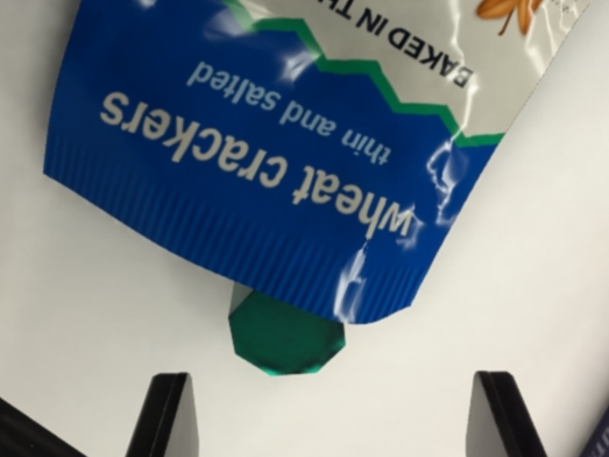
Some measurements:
the point at (x=497, y=43) distance to camera	0.179 metres
range the point at (x=396, y=231) to the point at (x=501, y=201)	0.067 metres
d_depth(the point at (x=57, y=286), the point at (x=396, y=231))	0.065 metres
estimated depth of the point at (x=474, y=366)	0.276 metres
camera-to-point at (x=220, y=409) distance	0.287 metres
measured depth of the point at (x=13, y=100)	0.220 metres
sensor-to-point at (x=501, y=201) distance	0.238 metres
